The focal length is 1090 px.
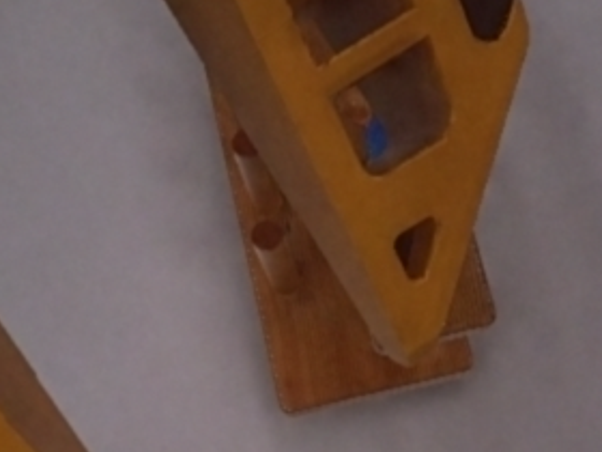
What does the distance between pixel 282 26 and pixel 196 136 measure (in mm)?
317

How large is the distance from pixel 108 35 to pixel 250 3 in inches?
13.43

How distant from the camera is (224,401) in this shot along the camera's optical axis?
384mm

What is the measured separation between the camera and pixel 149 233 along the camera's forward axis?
1.325 feet

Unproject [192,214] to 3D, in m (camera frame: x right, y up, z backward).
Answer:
(-0.039, 0.004, -0.405)

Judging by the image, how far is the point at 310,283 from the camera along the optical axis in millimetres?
378

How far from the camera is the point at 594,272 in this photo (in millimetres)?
388

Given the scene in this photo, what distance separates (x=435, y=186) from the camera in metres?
0.109

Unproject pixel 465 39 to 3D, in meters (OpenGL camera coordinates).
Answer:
(0.016, 0.018, -0.105)

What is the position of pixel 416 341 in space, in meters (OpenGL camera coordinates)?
(0.012, -0.012, -0.114)

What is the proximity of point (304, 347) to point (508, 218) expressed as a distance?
90 millimetres

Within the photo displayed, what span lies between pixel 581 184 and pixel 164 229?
154 millimetres

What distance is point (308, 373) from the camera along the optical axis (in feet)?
1.210

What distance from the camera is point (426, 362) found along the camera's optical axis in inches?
14.46

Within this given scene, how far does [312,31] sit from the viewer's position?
0.327 metres

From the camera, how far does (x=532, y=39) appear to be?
41.7cm

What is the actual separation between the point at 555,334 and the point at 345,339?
7.7cm
